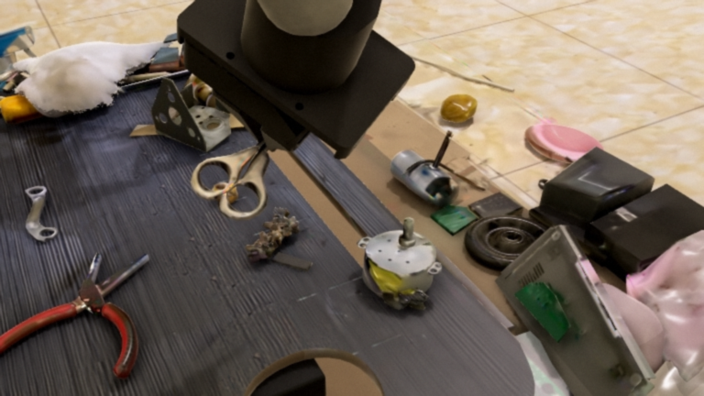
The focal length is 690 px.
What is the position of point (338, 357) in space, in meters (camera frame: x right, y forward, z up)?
(-0.008, 0.432, -0.099)

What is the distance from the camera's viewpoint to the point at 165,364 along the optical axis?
0.420m

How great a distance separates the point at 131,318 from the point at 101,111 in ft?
0.994

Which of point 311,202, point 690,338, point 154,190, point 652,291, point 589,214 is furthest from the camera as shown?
point 311,202

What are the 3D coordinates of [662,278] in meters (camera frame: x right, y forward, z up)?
(0.353, 0.789, -0.091)

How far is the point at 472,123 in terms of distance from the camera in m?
1.175

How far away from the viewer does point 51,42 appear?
58.14 inches

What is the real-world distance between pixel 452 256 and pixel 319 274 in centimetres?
42.8

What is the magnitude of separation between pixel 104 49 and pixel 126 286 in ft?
1.093

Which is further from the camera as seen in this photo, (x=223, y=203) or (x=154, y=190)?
(x=154, y=190)

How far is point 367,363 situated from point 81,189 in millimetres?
300

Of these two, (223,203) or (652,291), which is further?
(652,291)

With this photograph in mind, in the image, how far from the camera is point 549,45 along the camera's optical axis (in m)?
1.438

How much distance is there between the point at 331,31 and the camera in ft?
0.935

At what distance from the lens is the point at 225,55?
1.052 ft

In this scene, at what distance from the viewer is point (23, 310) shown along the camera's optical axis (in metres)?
0.459

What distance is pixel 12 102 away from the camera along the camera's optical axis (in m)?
0.650
